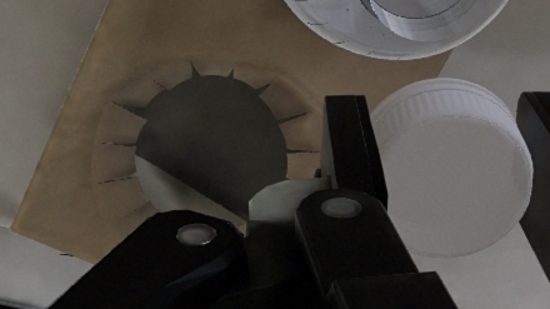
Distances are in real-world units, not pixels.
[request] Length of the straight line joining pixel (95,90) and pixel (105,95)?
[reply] The actual distance between pixel (95,90) and pixel (105,95) is close to 4 mm.
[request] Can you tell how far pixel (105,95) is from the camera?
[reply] The camera's distance to pixel (105,95) comes out to 327 mm.
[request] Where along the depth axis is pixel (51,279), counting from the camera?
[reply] From where the picture was taken, pixel (51,279) is about 500 mm away.
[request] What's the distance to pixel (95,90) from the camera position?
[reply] From the viewpoint of this photo, pixel (95,90) is 327 mm away.
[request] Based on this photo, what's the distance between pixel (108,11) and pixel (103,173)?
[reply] Pixel (108,11) and pixel (103,173) sit about 58 mm from each other.
